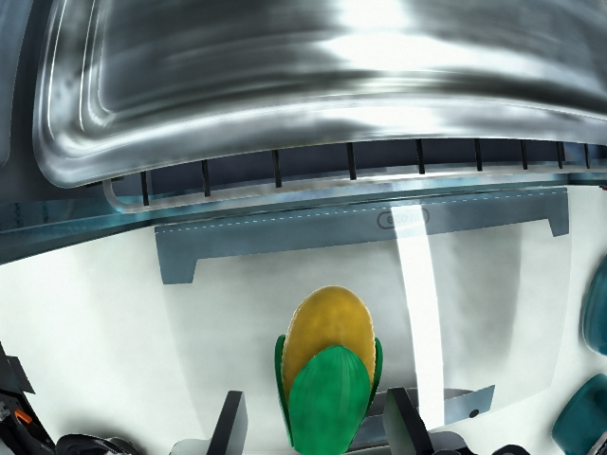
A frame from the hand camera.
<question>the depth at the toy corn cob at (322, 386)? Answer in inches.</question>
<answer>Around 3.7 in</answer>
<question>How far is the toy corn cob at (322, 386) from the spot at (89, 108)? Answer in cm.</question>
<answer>Around 11.6 cm</answer>
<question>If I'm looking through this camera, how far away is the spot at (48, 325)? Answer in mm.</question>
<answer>Around 184 mm</answer>
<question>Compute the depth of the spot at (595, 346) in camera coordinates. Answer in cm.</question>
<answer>Around 16.5 cm</answer>
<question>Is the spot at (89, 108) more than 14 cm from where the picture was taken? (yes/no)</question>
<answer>No</answer>
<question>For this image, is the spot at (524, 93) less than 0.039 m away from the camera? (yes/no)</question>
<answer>No</answer>
